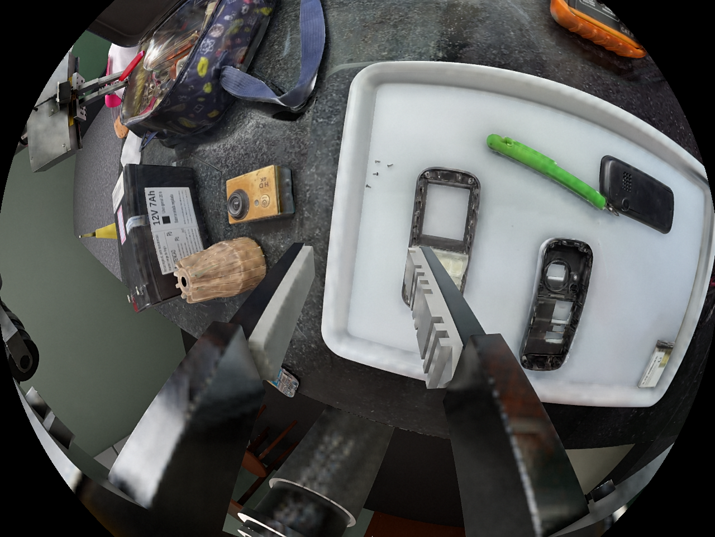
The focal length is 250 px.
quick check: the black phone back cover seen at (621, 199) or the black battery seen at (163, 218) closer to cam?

black phone back cover

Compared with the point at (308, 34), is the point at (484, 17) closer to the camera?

yes

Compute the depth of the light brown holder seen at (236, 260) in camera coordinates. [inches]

7.8

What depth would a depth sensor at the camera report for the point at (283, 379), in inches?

9.9

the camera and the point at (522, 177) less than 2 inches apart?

no

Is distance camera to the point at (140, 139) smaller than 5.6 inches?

no

